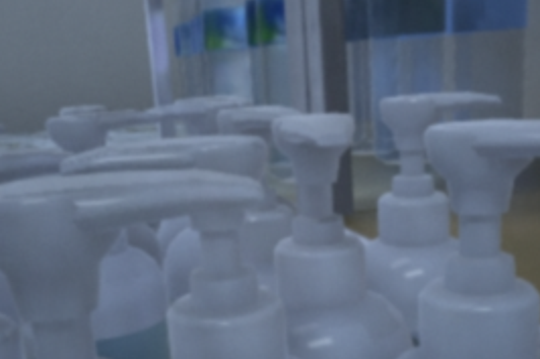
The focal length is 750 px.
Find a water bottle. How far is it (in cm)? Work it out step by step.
Position in the image: (398, 31)
Edge pixels: (369, 25), (446, 25)
Size in pixels = 446 - 369 = 77 px
Real size: about 7.9 cm
Distance from the camera = focal length * real size / size in pixels = 750 * 7.9 / 77 = 76.9 cm
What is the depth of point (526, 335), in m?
0.16
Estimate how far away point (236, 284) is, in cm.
16.3
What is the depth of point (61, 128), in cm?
27.8
